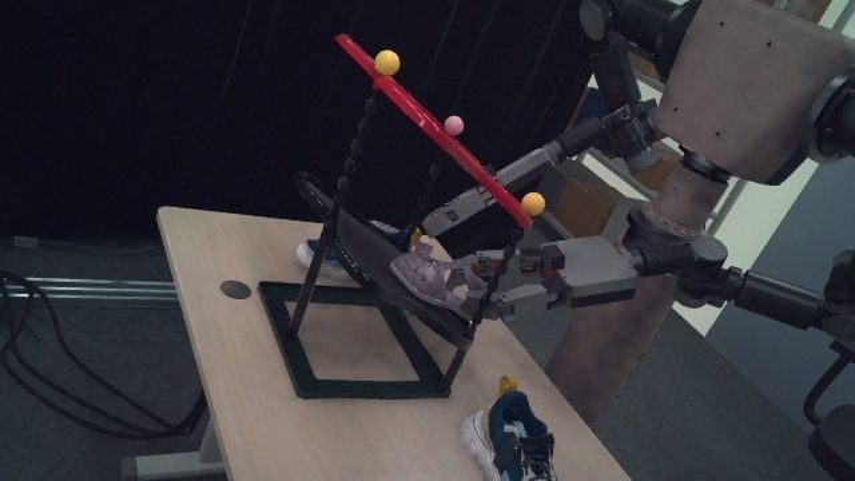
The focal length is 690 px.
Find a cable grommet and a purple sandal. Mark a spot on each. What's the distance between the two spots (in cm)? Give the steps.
Cable grommet: at (229, 290), depth ~ 109.9 cm
Purple sandal: at (430, 274), depth ~ 100.0 cm
Offset across the image ~ 32.0 cm
Depth offset = 109.9 - 100.0 = 9.9 cm
Straight-line distance = sqrt(offset across the image**2 + depth offset**2) = sqrt(32.0**2 + 9.9**2) = 33.5 cm
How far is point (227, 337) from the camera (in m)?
1.002
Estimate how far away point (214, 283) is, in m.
1.103
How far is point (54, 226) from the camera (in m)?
2.040
